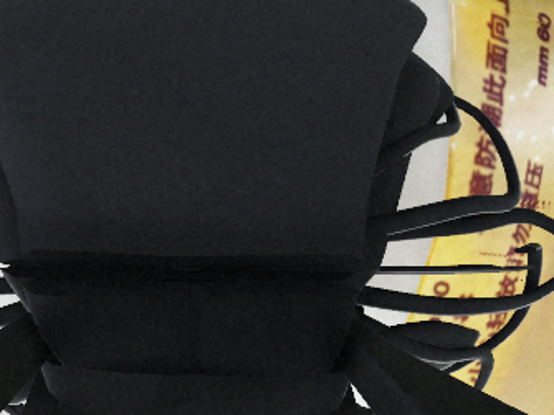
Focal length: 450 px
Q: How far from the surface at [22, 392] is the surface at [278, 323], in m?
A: 0.082
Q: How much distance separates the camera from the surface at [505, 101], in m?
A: 0.209
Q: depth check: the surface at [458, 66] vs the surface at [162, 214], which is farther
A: surface at [458, 66]
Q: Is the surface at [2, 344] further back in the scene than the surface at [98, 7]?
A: No
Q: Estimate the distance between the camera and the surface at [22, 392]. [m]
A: 0.107
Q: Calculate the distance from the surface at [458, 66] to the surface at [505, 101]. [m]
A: 0.034
